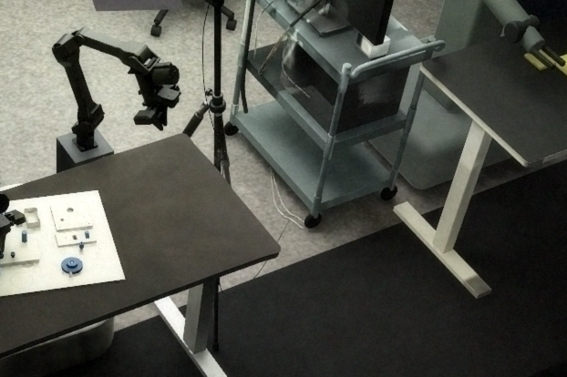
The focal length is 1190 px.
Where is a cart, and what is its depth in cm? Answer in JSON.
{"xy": [316, 131], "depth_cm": 450.3}
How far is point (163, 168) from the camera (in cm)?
380.6
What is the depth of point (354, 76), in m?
4.155
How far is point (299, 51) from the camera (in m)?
4.463
